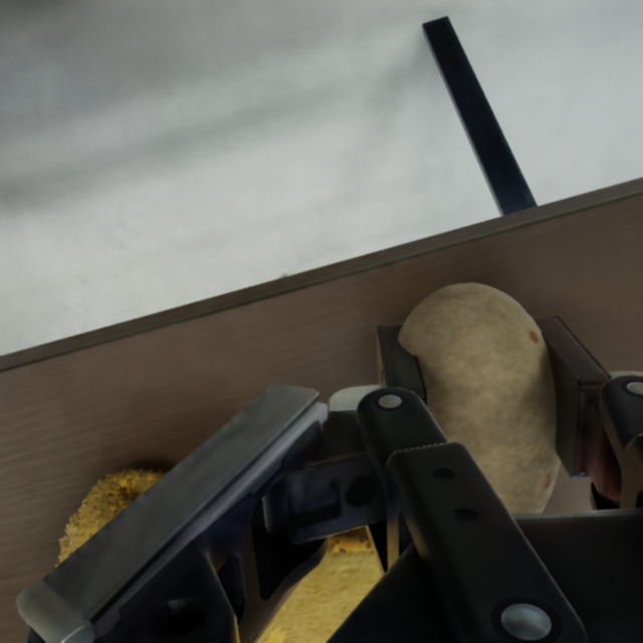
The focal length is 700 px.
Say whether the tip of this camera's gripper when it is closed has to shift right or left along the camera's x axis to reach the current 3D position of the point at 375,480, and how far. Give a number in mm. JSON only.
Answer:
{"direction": "left", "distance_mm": 26}

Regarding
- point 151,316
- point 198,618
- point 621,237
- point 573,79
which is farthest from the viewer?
point 573,79

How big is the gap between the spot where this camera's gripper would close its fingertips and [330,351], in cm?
4.1

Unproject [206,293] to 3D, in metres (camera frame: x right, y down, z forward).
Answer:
(-0.154, -0.037, 0.933)

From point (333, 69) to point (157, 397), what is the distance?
2.336 ft

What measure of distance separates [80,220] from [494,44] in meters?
0.556

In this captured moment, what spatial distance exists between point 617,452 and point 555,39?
2.697 ft

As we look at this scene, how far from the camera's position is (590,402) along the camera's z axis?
13.1 cm

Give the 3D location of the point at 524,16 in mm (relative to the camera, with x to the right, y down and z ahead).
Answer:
(237, -355, 809)

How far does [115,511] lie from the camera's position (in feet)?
0.597

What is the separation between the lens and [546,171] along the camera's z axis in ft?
2.862

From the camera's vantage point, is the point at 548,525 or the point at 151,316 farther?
the point at 151,316

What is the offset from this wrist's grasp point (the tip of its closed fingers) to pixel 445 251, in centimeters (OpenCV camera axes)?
(-0.2, -2.7, 1.4)

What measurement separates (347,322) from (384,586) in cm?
11.1

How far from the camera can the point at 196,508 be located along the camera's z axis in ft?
0.300

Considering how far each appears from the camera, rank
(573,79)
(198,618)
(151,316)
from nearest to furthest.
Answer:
(198,618), (151,316), (573,79)

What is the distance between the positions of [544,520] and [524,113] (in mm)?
832

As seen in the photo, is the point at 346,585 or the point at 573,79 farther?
the point at 573,79

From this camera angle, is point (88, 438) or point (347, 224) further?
point (347, 224)

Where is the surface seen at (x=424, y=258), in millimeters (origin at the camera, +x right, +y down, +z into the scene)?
(27, -17, 185)

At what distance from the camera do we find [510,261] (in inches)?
7.30

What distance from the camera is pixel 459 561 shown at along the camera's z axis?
0.258ft

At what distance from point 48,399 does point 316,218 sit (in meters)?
0.717

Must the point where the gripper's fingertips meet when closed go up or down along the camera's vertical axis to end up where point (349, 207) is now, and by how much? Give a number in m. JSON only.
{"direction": "up", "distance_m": 0.154}

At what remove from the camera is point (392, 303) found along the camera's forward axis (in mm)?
190

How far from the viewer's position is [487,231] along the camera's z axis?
186 mm

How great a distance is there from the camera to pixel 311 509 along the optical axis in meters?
0.119
